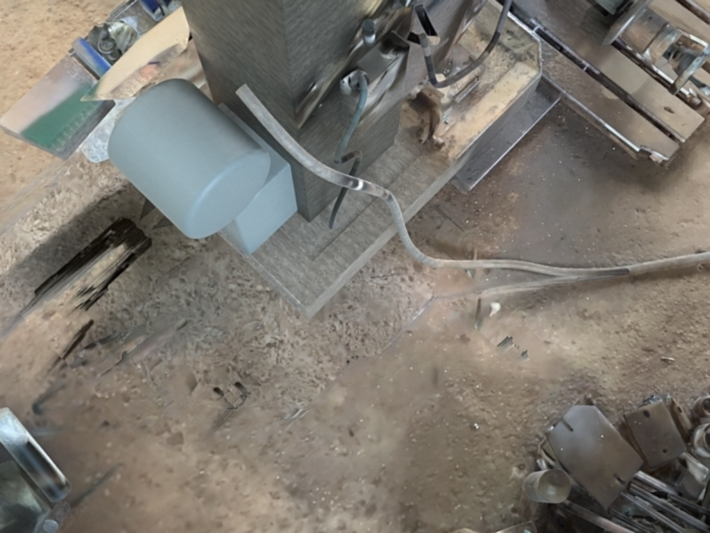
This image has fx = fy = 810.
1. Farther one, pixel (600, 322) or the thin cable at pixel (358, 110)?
When pixel (600, 322) and the thin cable at pixel (358, 110) are compared by camera distance, the farther is pixel (600, 322).
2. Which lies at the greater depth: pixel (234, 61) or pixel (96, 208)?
Ranking pixel (234, 61) and pixel (96, 208) by depth, the farther comes out as pixel (96, 208).
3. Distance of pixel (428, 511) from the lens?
From the viewpoint of this photo, pixel (428, 511) is 8.4 feet away.
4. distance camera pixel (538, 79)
Pixel (538, 79) sits 9.0 feet from the camera.
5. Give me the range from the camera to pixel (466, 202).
Pixel (466, 202) appears at a camera distance of 9.3 feet.
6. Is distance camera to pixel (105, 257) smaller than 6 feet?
no
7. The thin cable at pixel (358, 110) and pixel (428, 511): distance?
Going straight from the thin cable at pixel (358, 110) to pixel (428, 511) covers 4.4 feet.
